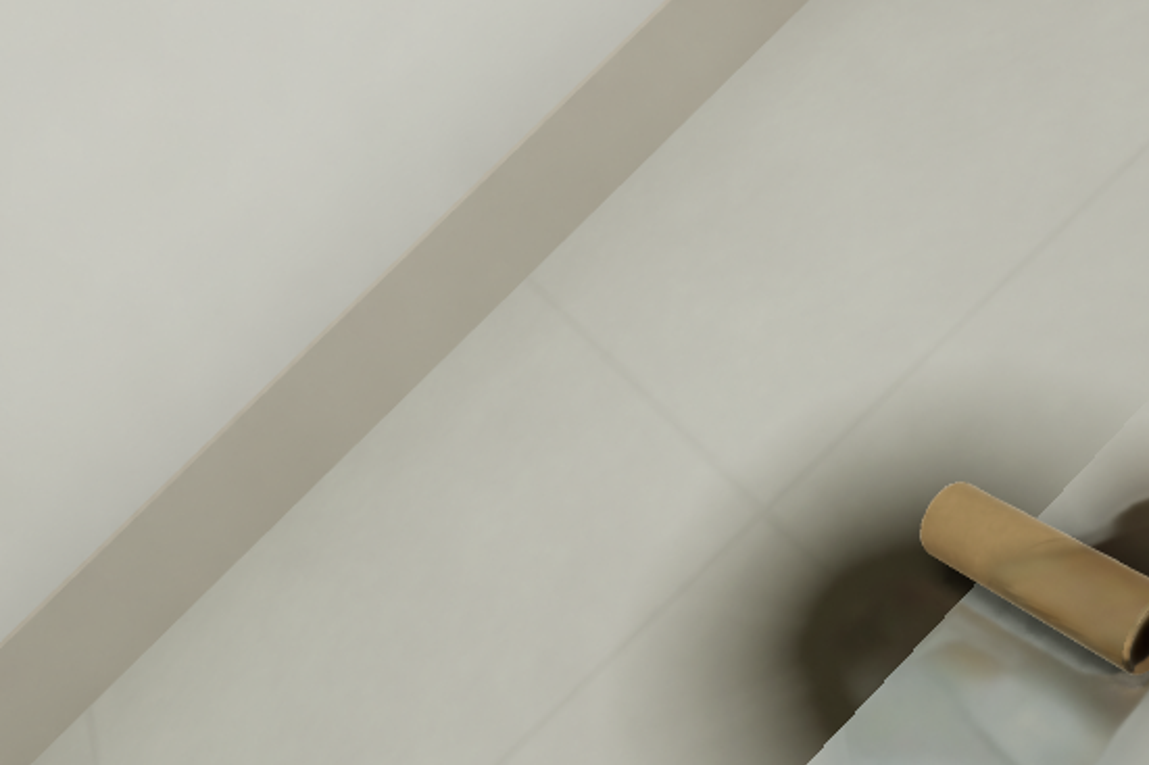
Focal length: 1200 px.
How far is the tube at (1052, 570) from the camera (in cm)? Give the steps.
Real size ≈ 4.8 cm
Edge pixels: (1028, 612), (1072, 538)
Size in the image = √((1072 - 1028)² + (612 - 538)²) = 86 px
Distance = focal length · real size / size in the image = 1200 · 4.8 / 86 = 67.0 cm
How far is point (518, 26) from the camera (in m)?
1.136
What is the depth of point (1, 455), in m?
1.054
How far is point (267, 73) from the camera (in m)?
1.041
